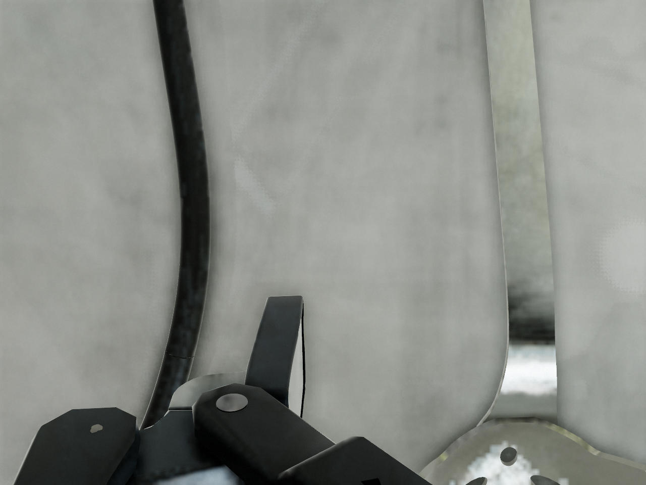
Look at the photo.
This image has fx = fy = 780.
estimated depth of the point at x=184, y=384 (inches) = 5.0
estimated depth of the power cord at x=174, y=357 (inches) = 6.8
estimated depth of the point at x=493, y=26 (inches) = 6.6
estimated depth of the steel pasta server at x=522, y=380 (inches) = 6.2
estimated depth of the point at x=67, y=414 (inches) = 4.3
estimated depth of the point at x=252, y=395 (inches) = 4.5
